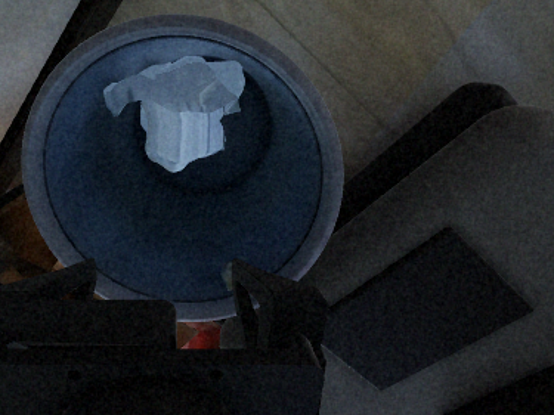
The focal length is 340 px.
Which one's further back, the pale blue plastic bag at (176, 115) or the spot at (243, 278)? The pale blue plastic bag at (176, 115).
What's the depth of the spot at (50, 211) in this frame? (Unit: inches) 10.9 in.
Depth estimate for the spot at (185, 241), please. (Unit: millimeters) 438 mm.
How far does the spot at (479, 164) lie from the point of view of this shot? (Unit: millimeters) 414 mm.
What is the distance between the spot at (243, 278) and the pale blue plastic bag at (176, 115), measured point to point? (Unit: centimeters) 33.8 cm.
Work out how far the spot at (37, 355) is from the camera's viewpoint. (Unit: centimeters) 8.1 cm.
